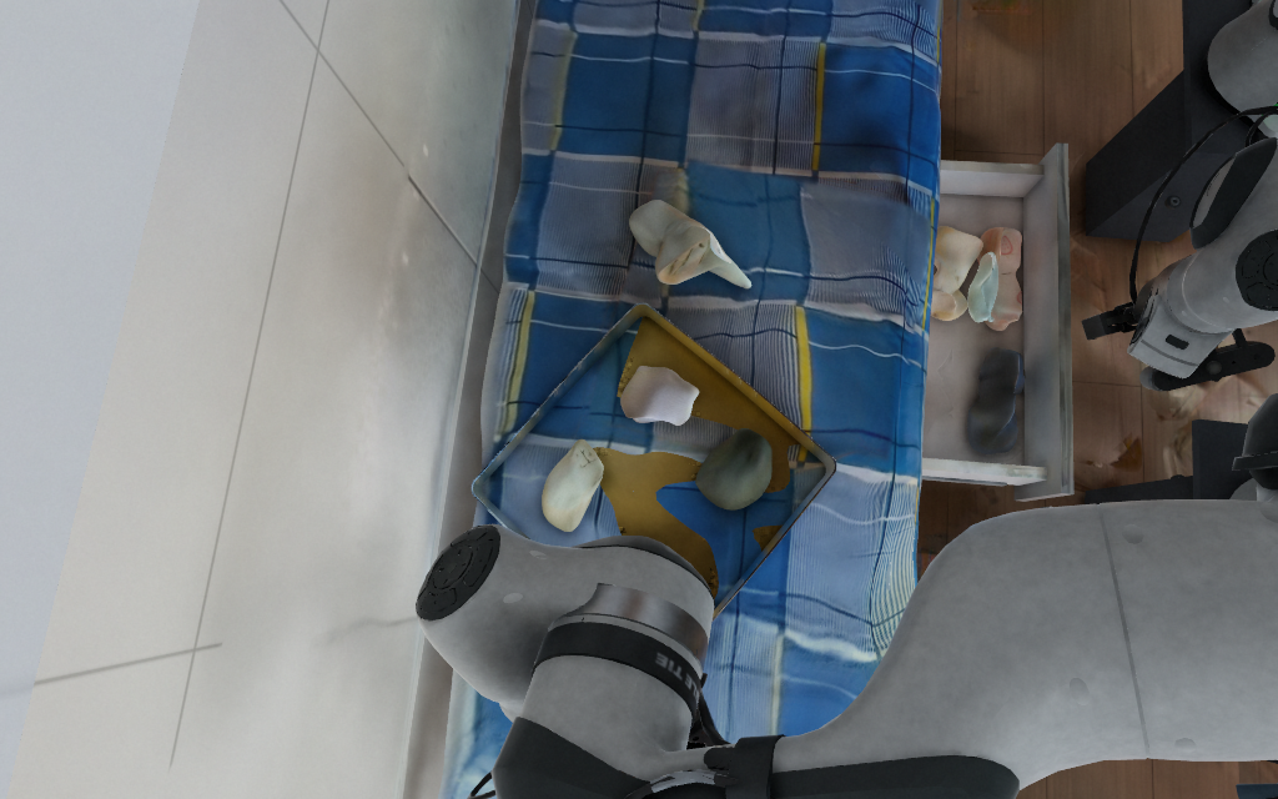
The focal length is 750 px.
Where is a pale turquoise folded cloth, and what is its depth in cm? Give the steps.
Position in the image: (980, 301)
Opposite edges: (978, 321), (989, 252)
Size in pixels = sqrt((989 - 978)^2 + (321 - 252)^2) = 70 px
Real size ≈ 10.0 cm
Depth = focal length * real size / size in pixels = 750 * 10.0 / 70 = 107.1 cm
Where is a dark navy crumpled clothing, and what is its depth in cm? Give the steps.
Position in the image: (995, 401)
Opposite edges: (988, 454), (1003, 348)
Size in pixels = sqrt((1003 - 988)^2 + (454 - 348)^2) = 107 px
Real size ≈ 15.0 cm
Depth = focal length * real size / size in pixels = 750 * 15.0 / 107 = 105.1 cm
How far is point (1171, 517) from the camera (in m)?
0.314
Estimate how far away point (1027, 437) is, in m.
1.062
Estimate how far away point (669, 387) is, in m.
0.804
